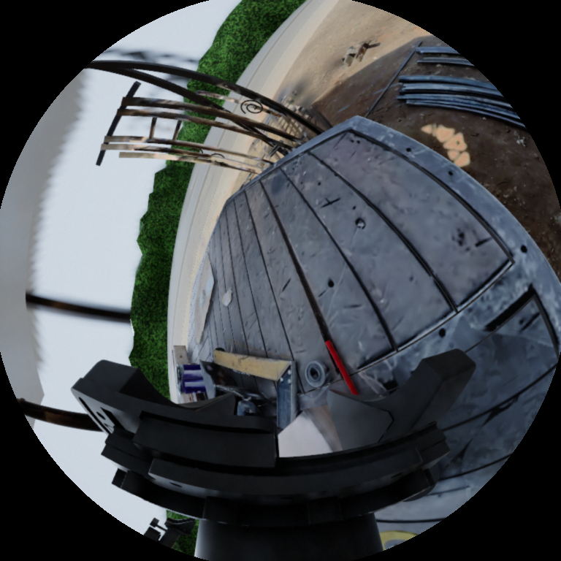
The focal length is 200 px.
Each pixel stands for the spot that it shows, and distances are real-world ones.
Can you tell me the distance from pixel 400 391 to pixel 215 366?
553 millimetres

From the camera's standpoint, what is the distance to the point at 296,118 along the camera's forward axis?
0.924 metres

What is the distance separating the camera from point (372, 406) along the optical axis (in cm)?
7.0

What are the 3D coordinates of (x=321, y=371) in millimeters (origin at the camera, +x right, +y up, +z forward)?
(54, -119, 239)

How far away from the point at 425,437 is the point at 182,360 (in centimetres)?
122.9

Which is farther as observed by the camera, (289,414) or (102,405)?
(289,414)

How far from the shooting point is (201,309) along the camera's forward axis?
0.832m

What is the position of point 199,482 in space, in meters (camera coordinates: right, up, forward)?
(-0.013, -0.032, 0.018)

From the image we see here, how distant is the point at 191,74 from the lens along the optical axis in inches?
21.73

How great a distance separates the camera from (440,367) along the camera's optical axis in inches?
1.56

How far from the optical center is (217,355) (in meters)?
0.485

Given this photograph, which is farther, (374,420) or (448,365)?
(374,420)

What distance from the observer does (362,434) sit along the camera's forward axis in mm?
73

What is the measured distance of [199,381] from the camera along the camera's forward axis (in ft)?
1.862

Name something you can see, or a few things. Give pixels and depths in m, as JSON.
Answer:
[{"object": "small grey ring", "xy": [316, 381], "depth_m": 0.240}, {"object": "yellow square ruler", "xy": [288, 412], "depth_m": 0.270}, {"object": "thin bar", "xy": [401, 98], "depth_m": 0.707}, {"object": "brown cardboard sheet", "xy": [208, 283], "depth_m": 0.770}]

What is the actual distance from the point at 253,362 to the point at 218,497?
14.67 inches

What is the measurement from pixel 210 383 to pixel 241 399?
112 mm
